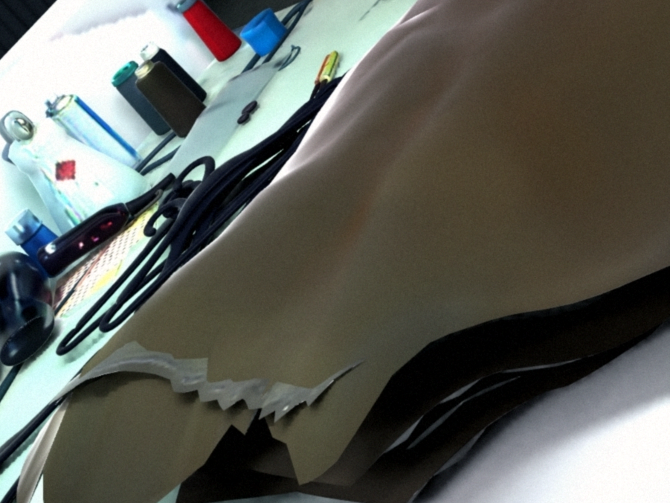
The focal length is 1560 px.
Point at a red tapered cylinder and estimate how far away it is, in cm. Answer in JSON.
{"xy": [225, 40], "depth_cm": 208.5}
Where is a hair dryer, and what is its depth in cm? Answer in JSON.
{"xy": [18, 277], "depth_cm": 175.8}
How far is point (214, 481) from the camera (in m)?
1.10
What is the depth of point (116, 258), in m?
1.75
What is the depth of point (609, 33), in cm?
103.3
